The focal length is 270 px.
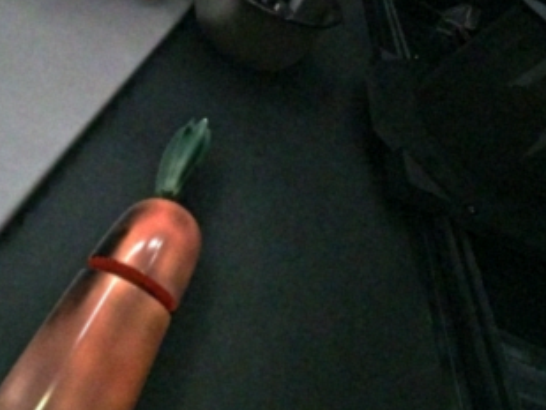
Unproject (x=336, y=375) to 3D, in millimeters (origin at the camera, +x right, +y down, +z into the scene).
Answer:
(25, 78, 130)

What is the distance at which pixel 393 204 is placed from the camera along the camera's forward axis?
222 millimetres

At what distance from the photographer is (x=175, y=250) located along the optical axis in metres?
0.086

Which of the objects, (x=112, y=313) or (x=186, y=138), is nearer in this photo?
(x=112, y=313)

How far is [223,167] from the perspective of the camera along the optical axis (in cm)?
16.1

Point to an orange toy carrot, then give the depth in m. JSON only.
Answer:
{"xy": [80, 407], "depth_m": 0.054}

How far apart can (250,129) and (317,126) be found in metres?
0.065

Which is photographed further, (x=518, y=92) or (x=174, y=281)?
(x=518, y=92)

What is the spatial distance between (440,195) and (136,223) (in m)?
0.184

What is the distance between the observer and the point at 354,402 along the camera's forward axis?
0.128 m

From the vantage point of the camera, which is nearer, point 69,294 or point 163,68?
point 69,294

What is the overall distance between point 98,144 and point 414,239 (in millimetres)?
213

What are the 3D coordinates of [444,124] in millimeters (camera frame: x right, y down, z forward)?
(115, -57, 223)

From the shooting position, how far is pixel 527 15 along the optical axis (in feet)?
0.643

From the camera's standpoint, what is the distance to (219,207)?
14.5 centimetres

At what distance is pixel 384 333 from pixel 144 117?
180 millimetres

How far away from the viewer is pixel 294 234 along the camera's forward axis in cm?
16.1

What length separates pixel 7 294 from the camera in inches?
3.12

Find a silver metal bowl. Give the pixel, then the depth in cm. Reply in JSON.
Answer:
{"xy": [274, 36], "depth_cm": 19.8}
